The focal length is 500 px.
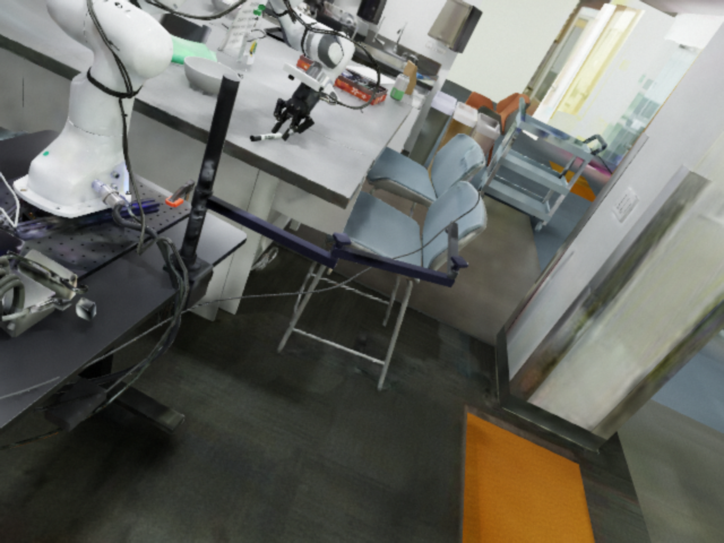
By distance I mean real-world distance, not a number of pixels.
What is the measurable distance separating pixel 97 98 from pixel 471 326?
242.8 cm

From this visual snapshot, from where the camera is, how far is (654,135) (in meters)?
2.200

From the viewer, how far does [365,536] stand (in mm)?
1672

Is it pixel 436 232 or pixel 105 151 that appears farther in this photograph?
pixel 436 232

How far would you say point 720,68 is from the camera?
1916 mm

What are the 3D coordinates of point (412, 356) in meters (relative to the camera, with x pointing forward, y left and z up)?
(2.532, -0.256, -0.435)

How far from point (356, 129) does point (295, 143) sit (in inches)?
16.54

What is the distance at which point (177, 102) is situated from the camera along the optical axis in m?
1.455

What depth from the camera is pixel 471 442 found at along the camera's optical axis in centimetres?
220.7

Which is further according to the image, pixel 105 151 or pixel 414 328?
pixel 414 328

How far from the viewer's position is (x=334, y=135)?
5.756 ft

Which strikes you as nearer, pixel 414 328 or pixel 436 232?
pixel 436 232

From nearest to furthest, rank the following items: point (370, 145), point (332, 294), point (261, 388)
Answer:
point (370, 145)
point (261, 388)
point (332, 294)

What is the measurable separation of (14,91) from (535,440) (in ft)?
8.675

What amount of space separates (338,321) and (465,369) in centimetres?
71.8

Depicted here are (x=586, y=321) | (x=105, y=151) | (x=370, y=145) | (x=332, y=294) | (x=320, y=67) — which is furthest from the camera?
(x=332, y=294)

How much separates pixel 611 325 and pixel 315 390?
1.308 m

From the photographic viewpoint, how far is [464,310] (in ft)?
10.138

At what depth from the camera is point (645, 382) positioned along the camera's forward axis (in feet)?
7.367

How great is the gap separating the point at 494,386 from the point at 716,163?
140.7 centimetres

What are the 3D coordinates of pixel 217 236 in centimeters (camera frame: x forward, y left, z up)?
(120.6, 34.9, 8.4)

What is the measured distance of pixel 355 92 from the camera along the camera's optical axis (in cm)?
228.0

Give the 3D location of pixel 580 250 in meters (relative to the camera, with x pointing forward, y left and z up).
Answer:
(2.406, -1.058, 0.101)
